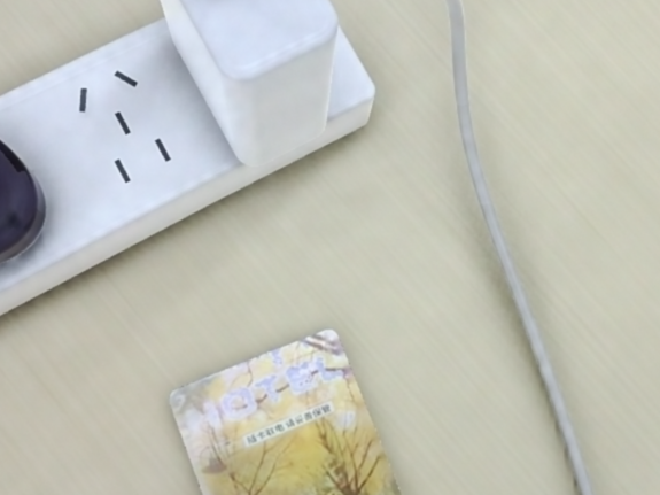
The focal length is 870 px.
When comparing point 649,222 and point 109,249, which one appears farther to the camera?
point 649,222

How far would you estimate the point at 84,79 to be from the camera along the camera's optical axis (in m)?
0.249

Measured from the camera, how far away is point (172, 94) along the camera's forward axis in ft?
0.819

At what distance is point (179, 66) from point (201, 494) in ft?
0.410

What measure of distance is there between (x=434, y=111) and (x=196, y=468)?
13.4 centimetres

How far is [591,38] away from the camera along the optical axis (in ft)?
0.951

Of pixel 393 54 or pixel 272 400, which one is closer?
pixel 272 400

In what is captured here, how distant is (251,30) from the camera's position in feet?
0.600

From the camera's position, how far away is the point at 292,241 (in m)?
0.271

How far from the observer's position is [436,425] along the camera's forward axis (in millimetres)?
263

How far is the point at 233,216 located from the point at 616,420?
5.29 inches

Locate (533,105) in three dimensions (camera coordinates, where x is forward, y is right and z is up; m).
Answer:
(0.284, 0.067, 0.047)

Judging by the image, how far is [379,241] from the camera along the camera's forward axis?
0.895ft

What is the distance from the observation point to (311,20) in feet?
0.604

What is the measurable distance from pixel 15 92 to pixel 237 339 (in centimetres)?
9.6

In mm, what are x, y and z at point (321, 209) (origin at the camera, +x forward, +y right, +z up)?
(274, -3, 12)

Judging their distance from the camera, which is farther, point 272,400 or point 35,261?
point 272,400
